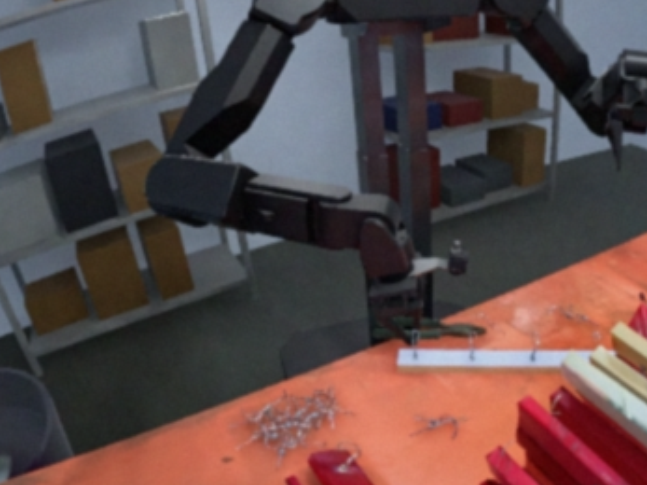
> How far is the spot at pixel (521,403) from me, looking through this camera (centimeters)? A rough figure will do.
~43 centimeters
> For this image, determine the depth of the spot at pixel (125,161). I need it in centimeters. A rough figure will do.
~193 centimeters
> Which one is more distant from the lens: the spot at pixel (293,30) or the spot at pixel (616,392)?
the spot at pixel (293,30)
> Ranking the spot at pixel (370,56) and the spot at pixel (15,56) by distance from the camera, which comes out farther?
the spot at pixel (15,56)
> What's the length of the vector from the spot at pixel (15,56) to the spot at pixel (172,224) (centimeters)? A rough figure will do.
~92 centimeters
